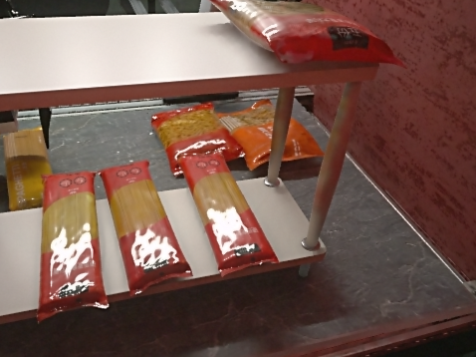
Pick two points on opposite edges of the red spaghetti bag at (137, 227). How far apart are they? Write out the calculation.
Actual span ≈ 7.7 cm
Opposite edges: (115, 233), (168, 219)
Span in pixels = √((168 - 115)² + (233 - 219)²) = 55 px
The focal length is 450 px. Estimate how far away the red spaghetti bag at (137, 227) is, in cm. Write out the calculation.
Distance = focal length · actual span / span in pixels = 450 · 7.7 / 55 = 63.0 cm
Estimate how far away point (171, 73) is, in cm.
43.5
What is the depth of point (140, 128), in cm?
102.7
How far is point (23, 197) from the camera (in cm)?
76.2
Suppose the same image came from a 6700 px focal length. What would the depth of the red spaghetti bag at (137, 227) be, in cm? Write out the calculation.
Distance = focal length · actual span / span in pixels = 6700 · 7.7 / 55 = 938.0 cm
